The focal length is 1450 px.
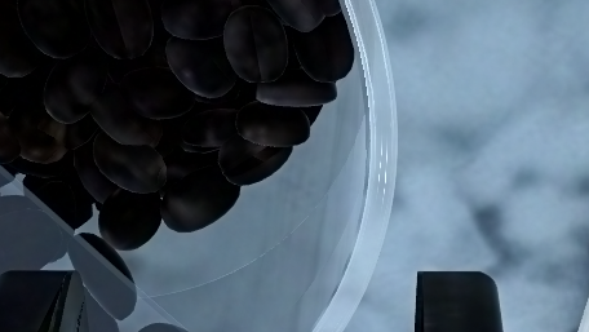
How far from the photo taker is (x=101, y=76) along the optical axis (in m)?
0.195

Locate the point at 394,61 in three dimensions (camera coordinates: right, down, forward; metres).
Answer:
(0.019, -0.020, 0.278)

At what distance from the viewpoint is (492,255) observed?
11.46 inches

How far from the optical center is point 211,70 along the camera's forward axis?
191mm

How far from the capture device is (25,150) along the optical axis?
0.201 m

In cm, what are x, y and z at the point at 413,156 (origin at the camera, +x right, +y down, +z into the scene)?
(2.3, -0.2, 28.5)

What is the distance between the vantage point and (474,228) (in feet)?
0.949

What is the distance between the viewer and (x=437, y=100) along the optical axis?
279 mm

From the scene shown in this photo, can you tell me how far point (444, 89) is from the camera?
278 mm

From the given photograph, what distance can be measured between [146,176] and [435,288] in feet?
0.281

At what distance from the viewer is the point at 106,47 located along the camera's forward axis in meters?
0.190

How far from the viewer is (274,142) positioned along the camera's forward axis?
0.194 m

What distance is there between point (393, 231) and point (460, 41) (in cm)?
4.3

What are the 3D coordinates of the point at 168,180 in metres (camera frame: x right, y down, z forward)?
(-0.018, 0.002, 0.210)
